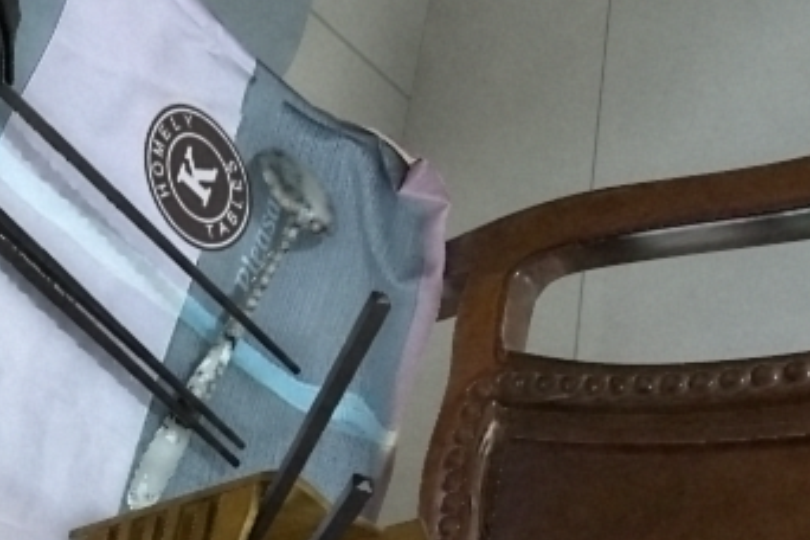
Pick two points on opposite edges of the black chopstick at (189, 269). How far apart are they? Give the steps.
Physical size ≈ 21.1 cm
Endpoints: (2, 89), (297, 373)
Apparent size = √((297 − 2)² + (373 − 89)²) = 409 px
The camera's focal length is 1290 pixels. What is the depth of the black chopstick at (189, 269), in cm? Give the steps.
Depth = focal length × physical size ÷ apparent size = 1290 × 21.1 ÷ 409 = 66.6 cm
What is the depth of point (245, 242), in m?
0.730
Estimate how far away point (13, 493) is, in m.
0.583
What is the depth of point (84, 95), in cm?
65.6
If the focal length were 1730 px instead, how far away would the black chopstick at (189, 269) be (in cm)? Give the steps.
Depth = focal length × physical size ÷ apparent size = 1730 × 21.1 ÷ 409 = 89.2 cm
